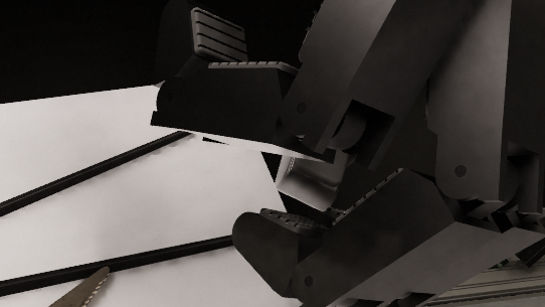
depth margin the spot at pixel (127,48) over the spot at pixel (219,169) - 106.0 centimeters
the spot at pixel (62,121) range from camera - 44.0 centimeters
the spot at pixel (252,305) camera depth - 27.0 centimeters
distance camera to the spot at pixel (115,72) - 144.2 centimeters
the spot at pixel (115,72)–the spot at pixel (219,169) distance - 111.8 centimeters
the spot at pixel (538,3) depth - 19.7 centimeters
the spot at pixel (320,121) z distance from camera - 17.8 centimeters
